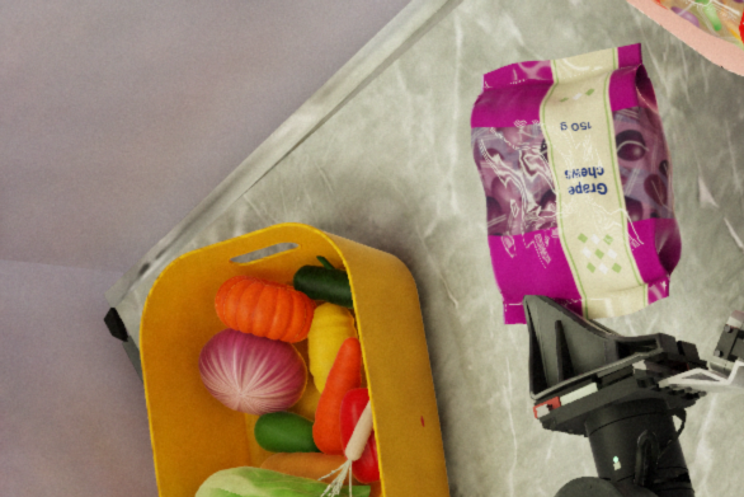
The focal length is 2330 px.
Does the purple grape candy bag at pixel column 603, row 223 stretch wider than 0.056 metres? yes
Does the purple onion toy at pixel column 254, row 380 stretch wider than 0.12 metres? no
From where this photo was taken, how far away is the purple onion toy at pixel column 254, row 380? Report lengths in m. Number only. 1.87
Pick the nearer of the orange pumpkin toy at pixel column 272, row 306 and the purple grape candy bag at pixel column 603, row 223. purple grape candy bag
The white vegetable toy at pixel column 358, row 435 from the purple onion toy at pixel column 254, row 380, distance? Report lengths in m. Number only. 0.12
